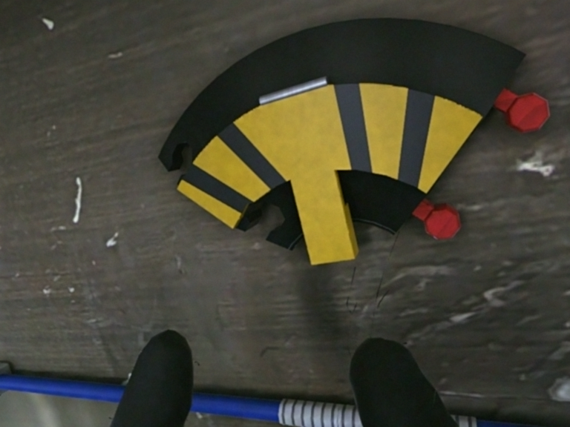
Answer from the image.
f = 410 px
| point (284,72) depth (centimeters) | 17.9 |
| point (73,265) depth (centimeters) | 26.6 |
| farthest of point (401,194) and point (102,134) | point (102,134) |
| depth margin point (73,24) over point (163,408) (centimeters) | 11.3 |
| depth to point (90,298) (centimeters) | 26.8 |
